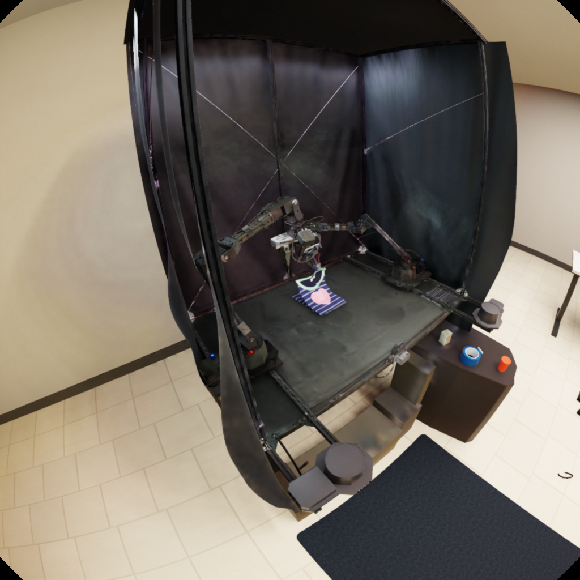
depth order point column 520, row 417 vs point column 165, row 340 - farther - Point column 165, row 340
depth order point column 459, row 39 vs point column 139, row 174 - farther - Point column 139, row 174
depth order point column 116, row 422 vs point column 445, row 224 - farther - Point column 116, row 422
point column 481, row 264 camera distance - 3.6 feet
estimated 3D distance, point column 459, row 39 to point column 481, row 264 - 3.6 feet
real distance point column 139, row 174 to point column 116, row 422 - 5.6 feet
